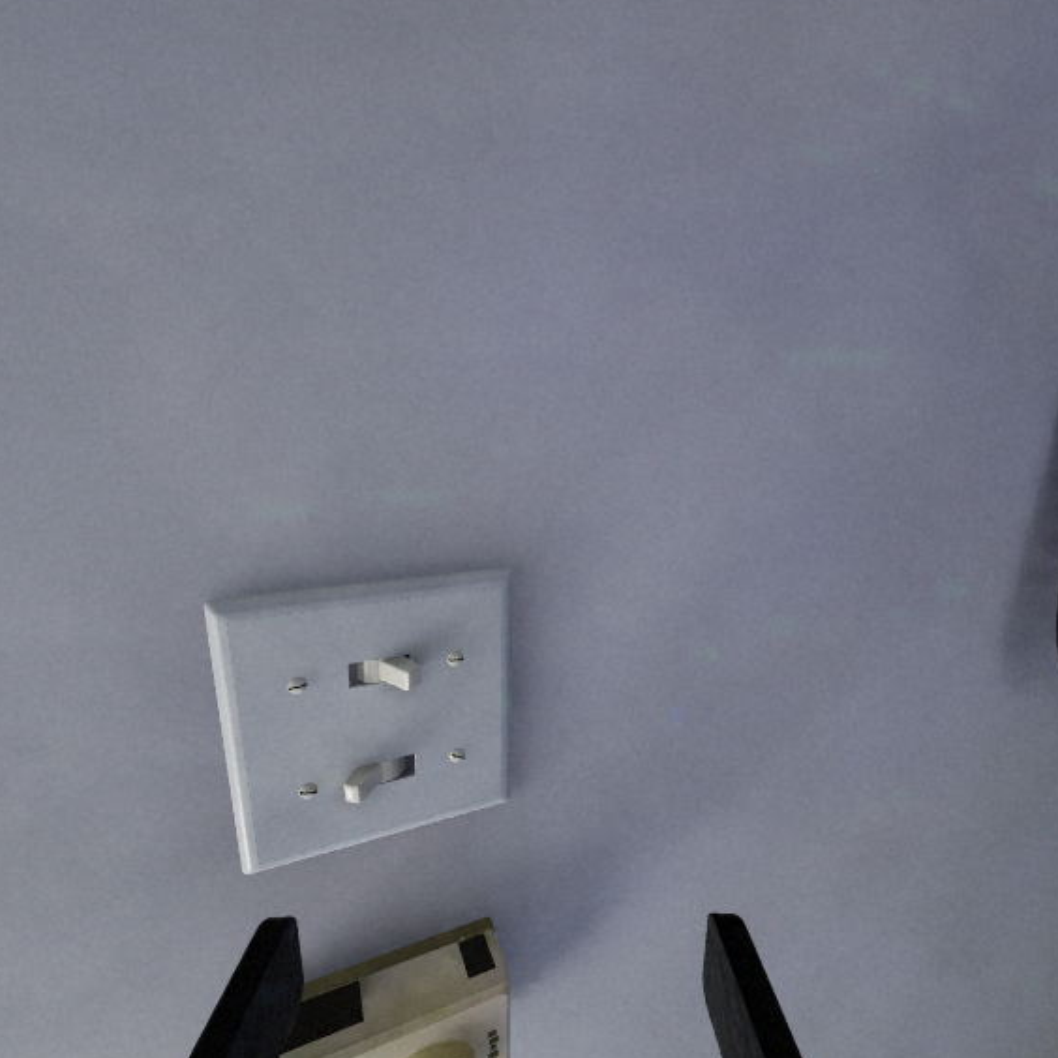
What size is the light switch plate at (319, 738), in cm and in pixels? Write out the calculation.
Physical span ≈ 11.2 cm
Edges: (223, 737), (512, 705)
Span in pixels = √((512 - 223)² + (737 - 705)²) = 291 px
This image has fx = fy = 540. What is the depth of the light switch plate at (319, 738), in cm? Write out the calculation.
Distance = focal length × physical span / span in pixels = 540 × 11.2 / 291 = 20.8 cm
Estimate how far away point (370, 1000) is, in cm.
23.6
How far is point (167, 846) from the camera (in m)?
0.20
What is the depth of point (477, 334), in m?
0.20
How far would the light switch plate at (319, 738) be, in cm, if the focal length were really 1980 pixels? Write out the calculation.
Distance = focal length × physical span / span in pixels = 1980 × 11.2 / 291 = 76.2 cm
